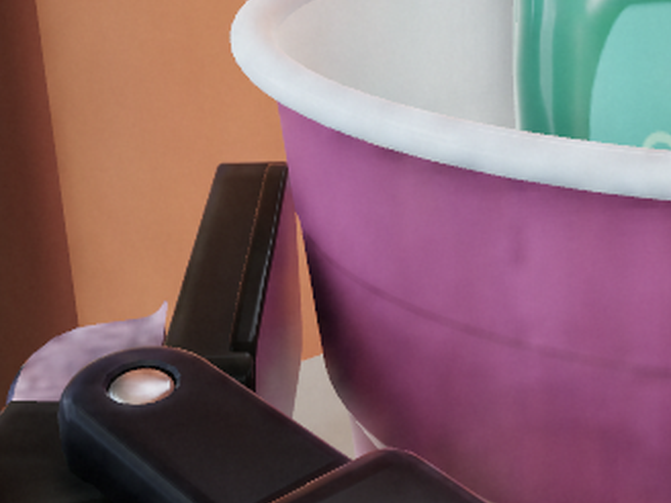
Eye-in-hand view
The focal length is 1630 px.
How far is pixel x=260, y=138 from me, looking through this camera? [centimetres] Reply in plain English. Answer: Somewhere near 43.7 centimeters.
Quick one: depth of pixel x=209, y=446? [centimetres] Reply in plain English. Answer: 10.7 centimeters from the camera.
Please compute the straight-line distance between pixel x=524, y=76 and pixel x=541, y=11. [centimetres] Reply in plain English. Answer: That's roughly 0.7 centimeters.
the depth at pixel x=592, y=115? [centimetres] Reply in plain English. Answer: Estimated at 15.8 centimeters.
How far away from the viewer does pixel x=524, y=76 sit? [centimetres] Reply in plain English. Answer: That's 16.2 centimeters.
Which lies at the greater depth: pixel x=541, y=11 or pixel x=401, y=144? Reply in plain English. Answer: pixel x=541, y=11
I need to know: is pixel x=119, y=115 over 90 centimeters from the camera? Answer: No
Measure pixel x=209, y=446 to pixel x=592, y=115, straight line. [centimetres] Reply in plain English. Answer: 6.6 centimeters or so.
